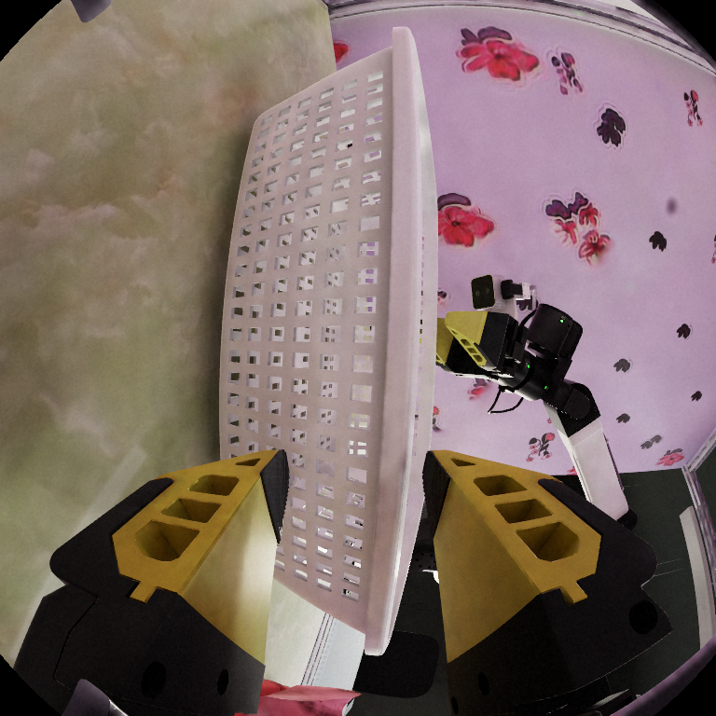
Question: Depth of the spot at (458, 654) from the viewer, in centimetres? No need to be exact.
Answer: about 5 centimetres

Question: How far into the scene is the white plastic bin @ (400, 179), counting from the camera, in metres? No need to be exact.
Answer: about 0.09 metres

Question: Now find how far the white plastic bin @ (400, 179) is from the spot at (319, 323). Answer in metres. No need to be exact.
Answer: about 0.06 metres

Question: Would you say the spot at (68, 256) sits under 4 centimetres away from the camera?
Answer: no

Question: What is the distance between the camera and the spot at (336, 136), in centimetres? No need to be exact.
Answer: about 12 centimetres

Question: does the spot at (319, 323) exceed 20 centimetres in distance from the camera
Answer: no

